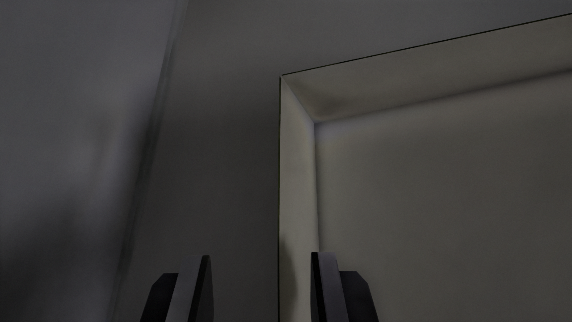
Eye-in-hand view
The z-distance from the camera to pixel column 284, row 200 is 15.8 cm.
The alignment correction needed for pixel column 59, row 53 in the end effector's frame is 11.5 cm to the left and 1.4 cm up.
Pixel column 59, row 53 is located 20.0 cm from the end effector's fingertips.
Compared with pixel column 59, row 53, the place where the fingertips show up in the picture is lower.
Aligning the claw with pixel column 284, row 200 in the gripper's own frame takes 0.5 cm to the right and 0.8 cm up.
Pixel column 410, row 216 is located 5.5 cm from the end effector's fingertips.
